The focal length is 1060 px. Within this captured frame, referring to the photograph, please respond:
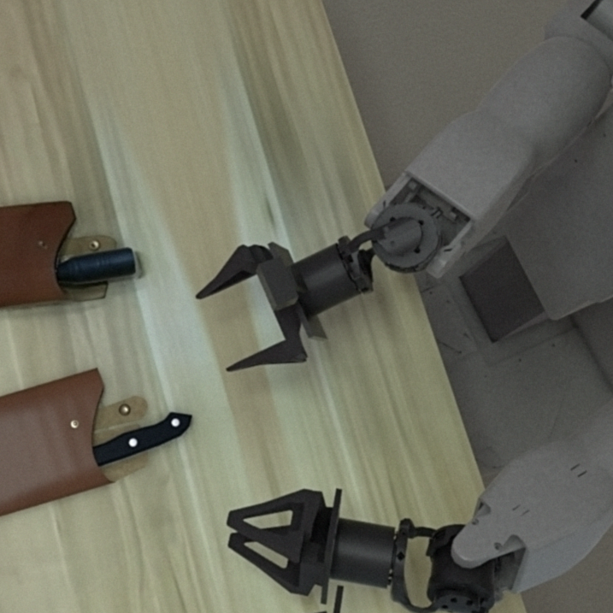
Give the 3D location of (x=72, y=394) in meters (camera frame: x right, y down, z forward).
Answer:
(-0.245, 0.092, 1.107)

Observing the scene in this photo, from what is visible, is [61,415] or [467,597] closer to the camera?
[467,597]

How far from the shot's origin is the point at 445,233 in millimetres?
1099

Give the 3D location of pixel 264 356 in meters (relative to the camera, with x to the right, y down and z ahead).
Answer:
(-0.041, 0.049, 1.047)

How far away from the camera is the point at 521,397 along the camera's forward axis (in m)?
1.74

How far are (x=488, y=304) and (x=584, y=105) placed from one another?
24.12 inches

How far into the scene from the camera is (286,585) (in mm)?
1015

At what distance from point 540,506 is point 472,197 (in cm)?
29.7

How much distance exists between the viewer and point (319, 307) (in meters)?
1.05

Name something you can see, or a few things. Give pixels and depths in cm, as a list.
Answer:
- brown leather blade guard (9, 474): 107.6 cm
- cleaver (114, 261): 113.1 cm

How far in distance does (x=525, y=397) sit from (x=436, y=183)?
2.545ft

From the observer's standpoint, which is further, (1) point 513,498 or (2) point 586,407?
(2) point 586,407

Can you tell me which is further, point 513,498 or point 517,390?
point 517,390

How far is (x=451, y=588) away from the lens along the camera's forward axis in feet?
3.18

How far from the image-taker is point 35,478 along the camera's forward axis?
3.539ft

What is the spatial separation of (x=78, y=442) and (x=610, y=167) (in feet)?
2.22

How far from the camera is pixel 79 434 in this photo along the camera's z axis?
1.10m

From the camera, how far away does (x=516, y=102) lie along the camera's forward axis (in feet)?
3.62
